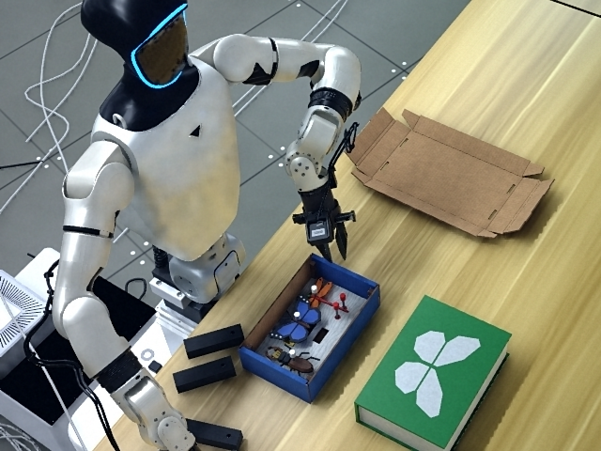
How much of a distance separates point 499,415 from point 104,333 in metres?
0.608

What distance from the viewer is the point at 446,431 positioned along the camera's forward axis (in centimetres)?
150.6

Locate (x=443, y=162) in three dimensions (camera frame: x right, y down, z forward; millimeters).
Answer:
(260, -115, 1902)

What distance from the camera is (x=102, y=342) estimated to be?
1.395 m

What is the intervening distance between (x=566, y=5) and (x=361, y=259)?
757mm

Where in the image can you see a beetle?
(301, 365)

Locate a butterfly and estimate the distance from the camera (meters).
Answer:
(305, 314), 1.688 meters

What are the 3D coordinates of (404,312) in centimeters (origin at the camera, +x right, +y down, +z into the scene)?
(17.0, 14.2, 171.3)

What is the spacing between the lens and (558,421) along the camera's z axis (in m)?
1.568

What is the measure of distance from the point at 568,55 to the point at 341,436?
0.921 meters

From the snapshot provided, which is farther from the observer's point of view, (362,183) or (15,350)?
(15,350)

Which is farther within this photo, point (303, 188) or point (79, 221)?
point (303, 188)

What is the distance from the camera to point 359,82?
1.626 metres

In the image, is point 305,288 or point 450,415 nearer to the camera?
point 450,415

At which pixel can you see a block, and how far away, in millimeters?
[214, 368], 1653 millimeters

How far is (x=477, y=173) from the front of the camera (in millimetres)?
1878

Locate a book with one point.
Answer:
[422,391]

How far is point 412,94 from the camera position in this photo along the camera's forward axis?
2.020 m

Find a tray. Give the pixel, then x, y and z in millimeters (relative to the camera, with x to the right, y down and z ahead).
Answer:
(293, 290), at (-12, 107, 1721)

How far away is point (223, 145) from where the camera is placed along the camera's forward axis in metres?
1.547

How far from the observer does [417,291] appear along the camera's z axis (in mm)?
1736

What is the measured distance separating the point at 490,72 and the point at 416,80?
0.144 meters
